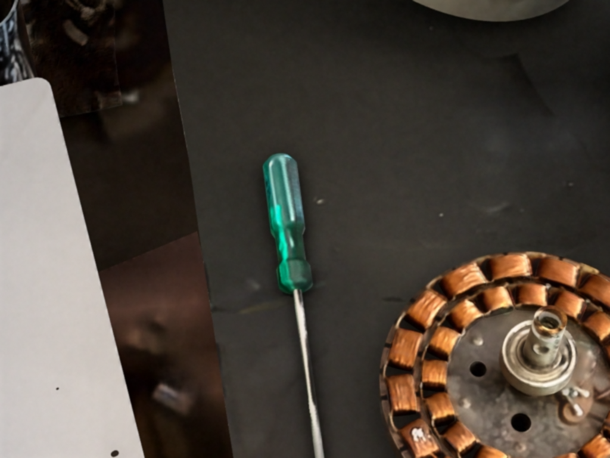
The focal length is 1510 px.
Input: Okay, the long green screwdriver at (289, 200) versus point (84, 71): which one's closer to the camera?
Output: the long green screwdriver at (289, 200)
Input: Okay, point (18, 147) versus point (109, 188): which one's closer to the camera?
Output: point (18, 147)
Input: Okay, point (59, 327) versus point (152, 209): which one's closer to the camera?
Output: point (59, 327)
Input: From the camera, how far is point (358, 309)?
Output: 800 mm
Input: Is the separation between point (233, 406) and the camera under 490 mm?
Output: no
